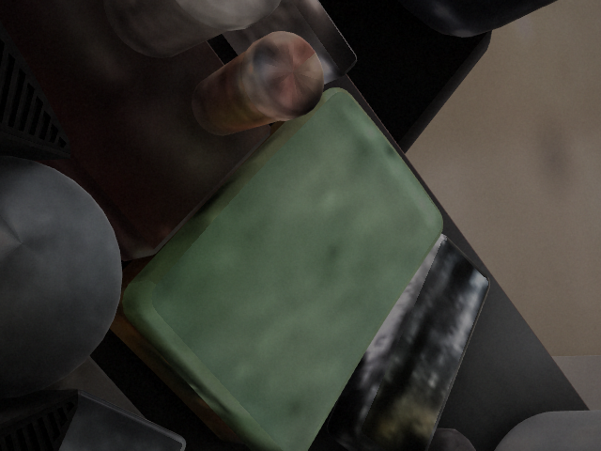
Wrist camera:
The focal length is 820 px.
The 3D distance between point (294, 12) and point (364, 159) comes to 0.069m.
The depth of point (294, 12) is 0.332m.
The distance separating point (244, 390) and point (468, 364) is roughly 0.178m.
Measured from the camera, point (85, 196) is 0.191m away.
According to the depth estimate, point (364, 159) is 0.353m from the camera.
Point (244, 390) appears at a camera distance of 0.300m.
